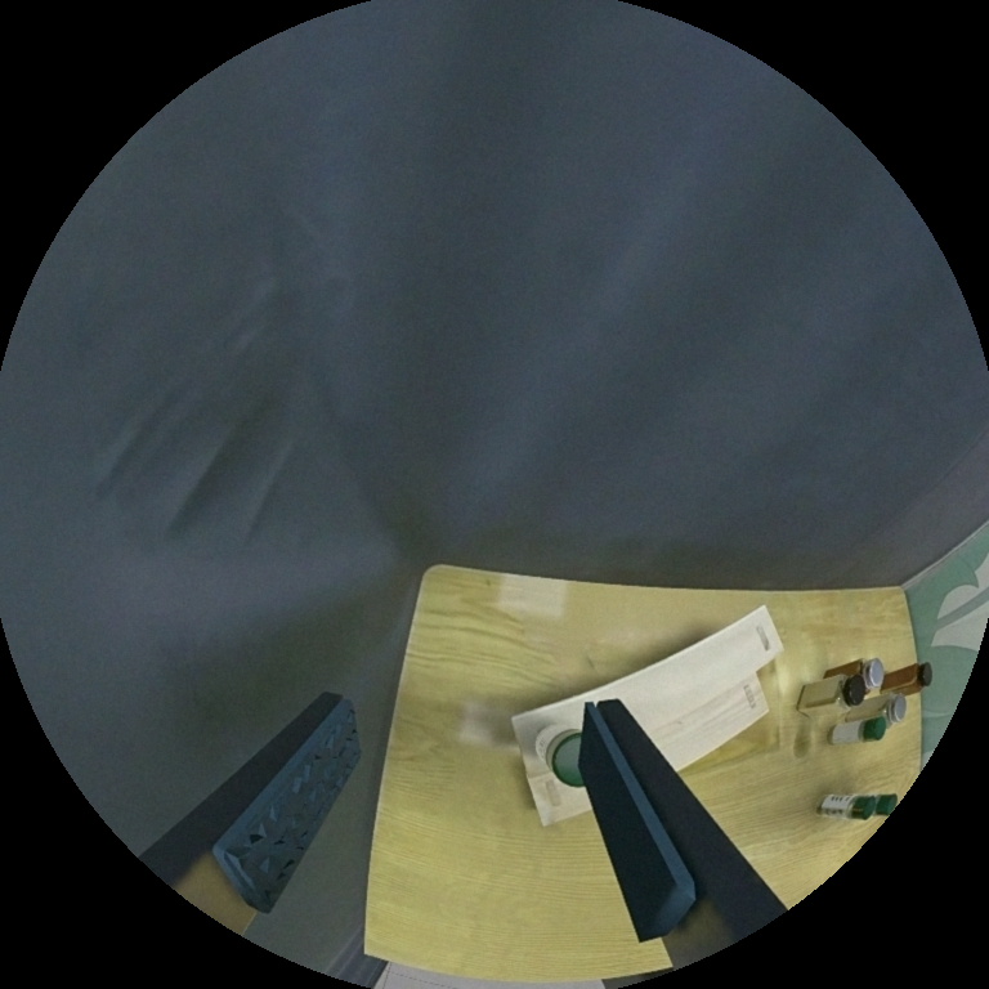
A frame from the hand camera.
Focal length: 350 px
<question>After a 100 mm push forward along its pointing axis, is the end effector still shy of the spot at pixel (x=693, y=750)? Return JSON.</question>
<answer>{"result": true}</answer>
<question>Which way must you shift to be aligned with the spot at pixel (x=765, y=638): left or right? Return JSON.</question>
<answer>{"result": "right"}</answer>
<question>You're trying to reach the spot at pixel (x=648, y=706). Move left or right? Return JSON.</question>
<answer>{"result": "right"}</answer>
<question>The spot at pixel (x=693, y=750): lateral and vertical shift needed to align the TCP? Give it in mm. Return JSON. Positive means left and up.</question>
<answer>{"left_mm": -219, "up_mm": -202}</answer>
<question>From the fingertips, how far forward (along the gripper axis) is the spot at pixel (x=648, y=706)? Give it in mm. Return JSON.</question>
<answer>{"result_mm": 188}</answer>
